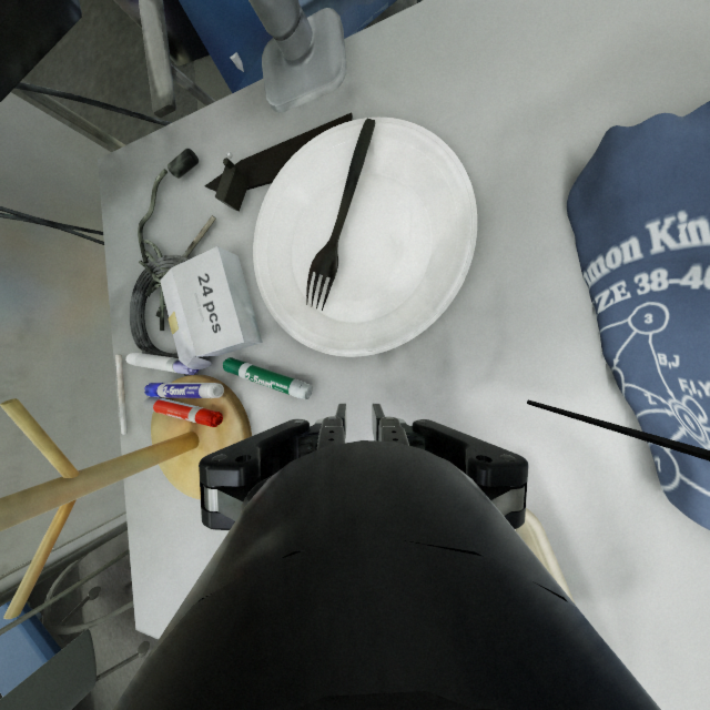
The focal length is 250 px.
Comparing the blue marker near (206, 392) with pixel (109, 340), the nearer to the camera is the blue marker near (206, 392).
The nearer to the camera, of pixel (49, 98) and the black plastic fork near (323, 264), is the black plastic fork near (323, 264).
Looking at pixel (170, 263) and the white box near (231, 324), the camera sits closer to the white box near (231, 324).
